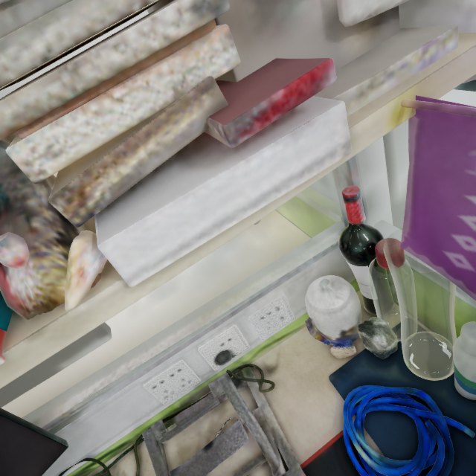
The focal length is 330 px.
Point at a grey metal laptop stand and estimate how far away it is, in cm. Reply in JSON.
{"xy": [217, 448], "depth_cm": 56.5}
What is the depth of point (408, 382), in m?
0.571
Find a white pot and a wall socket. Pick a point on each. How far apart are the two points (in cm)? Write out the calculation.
White pot: at (344, 327), depth: about 59.7 cm
Wall socket: at (211, 349), depth: about 63.1 cm
Gap in the image plane: about 24.8 cm
Depth gap = 63.1 - 59.7 = 3.4 cm
Straight-line distance = sqrt(gap in the image plane^2 + depth gap^2) = sqrt(24.8^2 + 3.4^2) = 25.0 cm
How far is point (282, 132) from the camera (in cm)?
22.3
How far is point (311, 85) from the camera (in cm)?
20.8
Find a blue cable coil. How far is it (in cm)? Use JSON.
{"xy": [396, 468], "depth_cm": 48.9}
